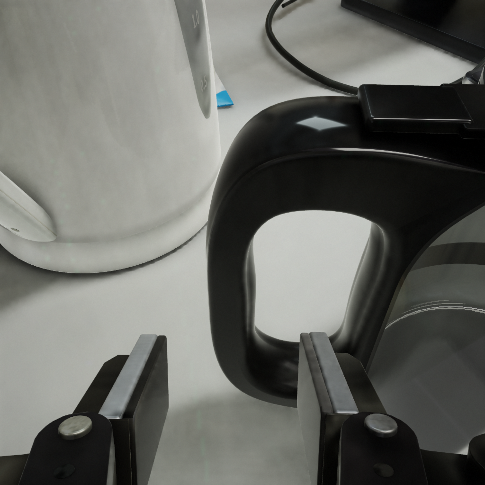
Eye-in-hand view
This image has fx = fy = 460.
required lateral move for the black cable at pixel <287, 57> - right
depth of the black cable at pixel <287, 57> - 0.46 metres
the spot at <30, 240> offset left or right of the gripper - left by 0.12 metres
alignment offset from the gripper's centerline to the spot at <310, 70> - right by 0.07 metres / up by 0.12 metres
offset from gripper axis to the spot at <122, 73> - left by 0.05 metres / up by 0.09 metres
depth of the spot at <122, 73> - 0.20 metres
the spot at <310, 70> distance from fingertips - 0.39 metres
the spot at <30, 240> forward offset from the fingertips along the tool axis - 0.14 metres
